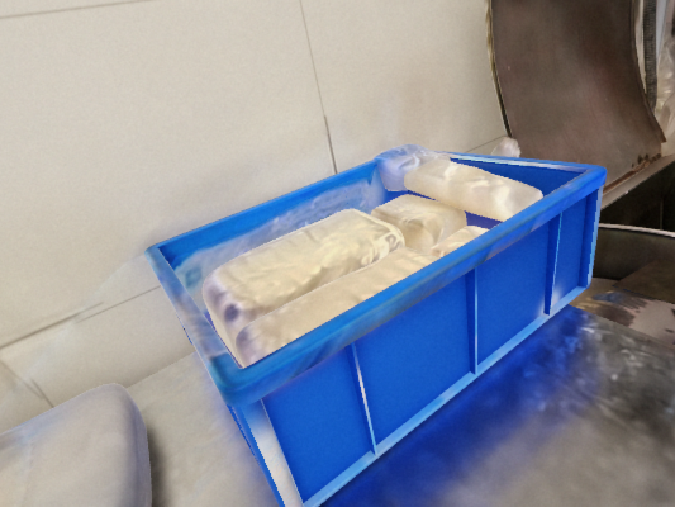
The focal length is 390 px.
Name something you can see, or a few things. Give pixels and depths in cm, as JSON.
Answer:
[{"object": "blue plastic crate", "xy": [474, 294], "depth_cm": 32.4}]

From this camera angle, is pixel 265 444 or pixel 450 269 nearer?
pixel 265 444

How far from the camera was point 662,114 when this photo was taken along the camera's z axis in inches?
32.09

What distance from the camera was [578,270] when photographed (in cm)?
43.7

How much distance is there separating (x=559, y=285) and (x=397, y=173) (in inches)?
10.33

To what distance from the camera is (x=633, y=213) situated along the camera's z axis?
75.1cm

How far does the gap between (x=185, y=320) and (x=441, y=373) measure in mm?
222

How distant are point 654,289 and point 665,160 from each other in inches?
23.70

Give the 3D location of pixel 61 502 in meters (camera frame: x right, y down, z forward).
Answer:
(-0.202, 0.182, 0.286)

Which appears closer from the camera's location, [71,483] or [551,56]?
[71,483]

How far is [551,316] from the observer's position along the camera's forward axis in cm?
41.7

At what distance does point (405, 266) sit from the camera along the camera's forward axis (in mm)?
392

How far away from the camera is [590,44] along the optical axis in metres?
0.707

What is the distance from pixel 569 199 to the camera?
14.03 inches

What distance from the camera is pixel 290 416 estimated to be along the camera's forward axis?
26.3cm

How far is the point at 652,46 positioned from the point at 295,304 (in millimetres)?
1018

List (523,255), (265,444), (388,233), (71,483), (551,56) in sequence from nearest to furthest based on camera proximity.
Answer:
(265,444), (71,483), (523,255), (388,233), (551,56)

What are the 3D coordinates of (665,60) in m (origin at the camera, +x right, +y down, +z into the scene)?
(0.840, -0.494, 0.990)
